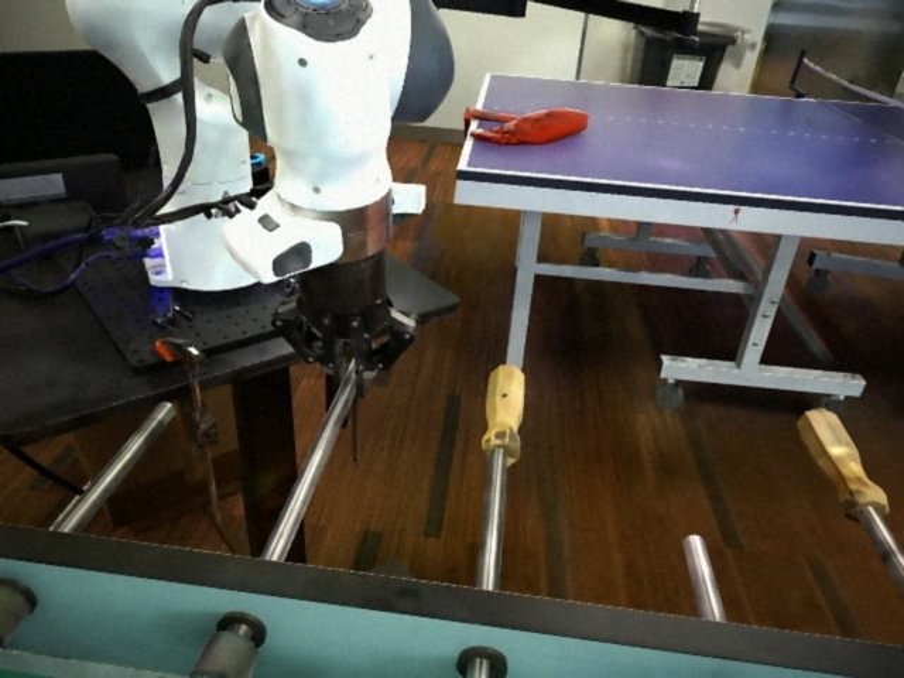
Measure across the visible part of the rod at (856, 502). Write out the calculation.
Actual span: about 3.3 cm
Endpoints: (843, 511), (879, 488)
Span in the image = sqrt((879 - 843)^2 + (511 - 488)^2) = 43 px
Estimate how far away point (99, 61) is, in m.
1.312
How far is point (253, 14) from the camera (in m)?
0.508
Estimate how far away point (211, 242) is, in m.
0.888
